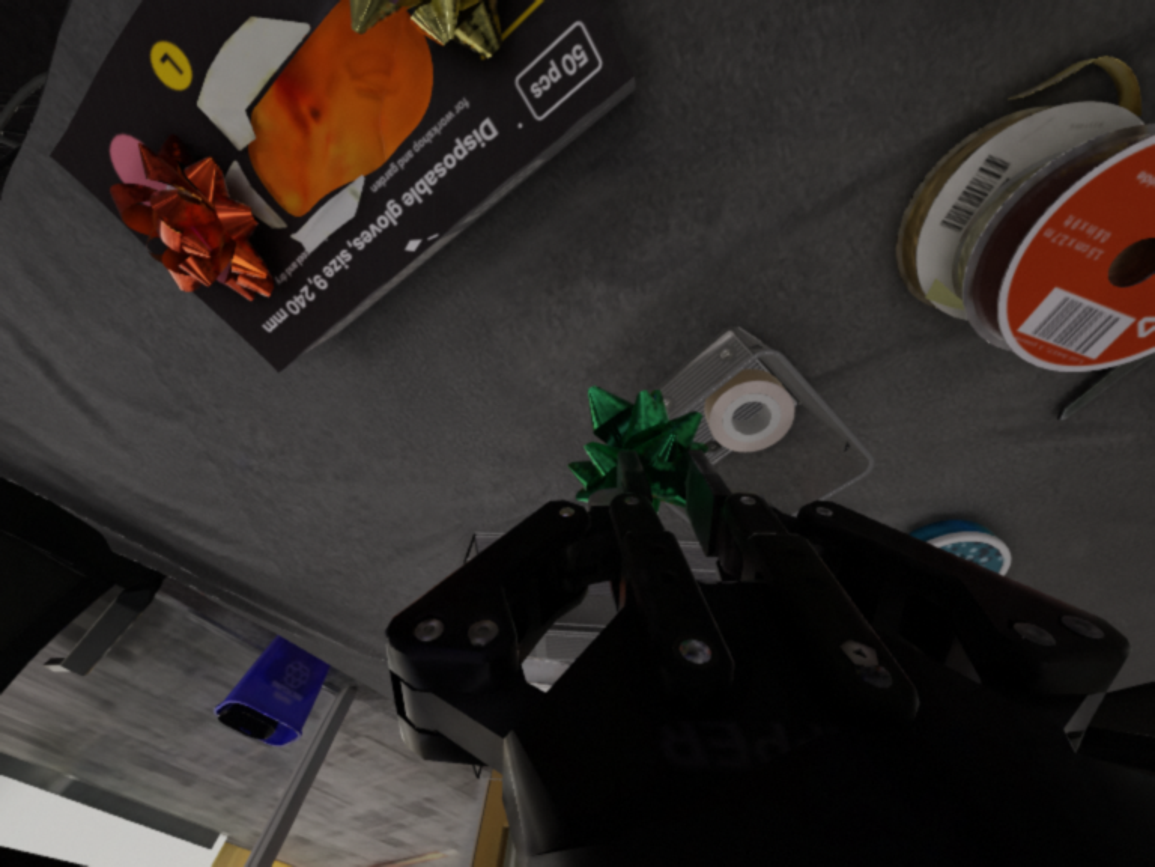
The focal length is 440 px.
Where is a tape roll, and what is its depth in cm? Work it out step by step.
Position in the image: (769, 426)
Endpoints: (715, 440), (783, 387)
Apparent span = sqrt((783 - 715)^2 + (440 - 387)^2) = 86 px
Real span ≈ 5.3 cm
Depth = focal length * real span / apparent span = 440 * 5.3 / 86 = 27.1 cm
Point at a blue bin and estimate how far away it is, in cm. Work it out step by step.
Position in the image: (295, 687)
Endpoints: (243, 675), (309, 713)
Apparent span = sqrt((309 - 243)^2 + (713 - 675)^2) = 76 px
Real span ≈ 26.0 cm
Depth = focal length * real span / apparent span = 440 * 26.0 / 76 = 150.5 cm
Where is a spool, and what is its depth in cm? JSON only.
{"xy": [999, 160], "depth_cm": 20.9}
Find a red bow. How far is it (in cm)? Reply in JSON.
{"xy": [173, 219], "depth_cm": 18.7}
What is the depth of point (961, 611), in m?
0.09
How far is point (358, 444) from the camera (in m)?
0.35
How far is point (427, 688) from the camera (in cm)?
7.6
